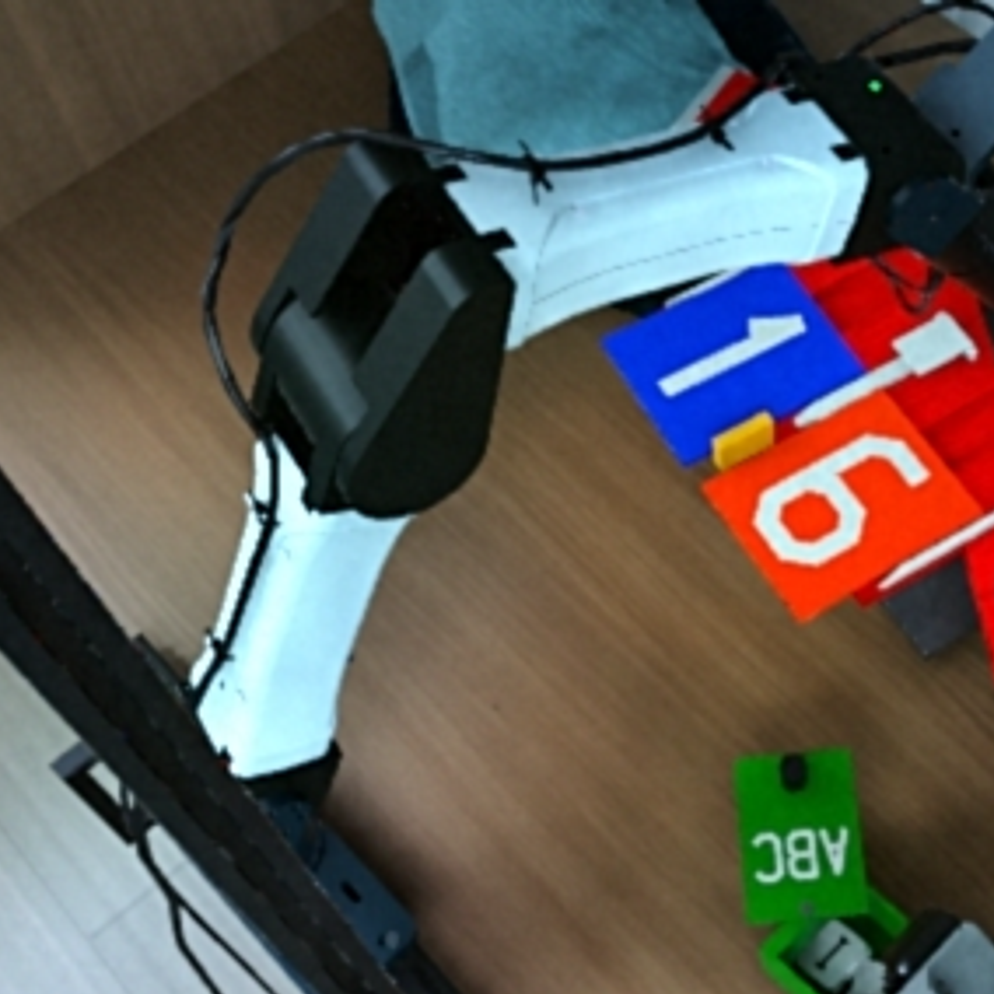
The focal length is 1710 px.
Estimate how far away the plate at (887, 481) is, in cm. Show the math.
Actual size ≈ 12.6 cm
Opposite edges: (749, 555), (934, 449)
Apparent size = √((934 − 749)² + (555 − 449)²) = 213 px
Depth = focal length × actual size / apparent size = 1710 × 12.6 / 213 = 101.2 cm
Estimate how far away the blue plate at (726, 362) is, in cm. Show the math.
Actual size ≈ 12.5 cm
Opposite edges: (640, 405), (822, 314)
Apparent size = √((822 − 640)² + (405 − 314)²) = 203 px
Depth = focal length × actual size / apparent size = 1710 × 12.5 / 203 = 105.3 cm
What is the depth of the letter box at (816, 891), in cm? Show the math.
Actual size ≈ 6.8 cm
Opposite edges: (746, 916), (864, 875)
Apparent size = √((864 − 746)² + (916 − 875)²) = 125 px
Depth = focal length × actual size / apparent size = 1710 × 6.8 / 125 = 93.0 cm
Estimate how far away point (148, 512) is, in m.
1.14
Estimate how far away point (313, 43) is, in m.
1.33
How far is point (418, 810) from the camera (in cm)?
102.8
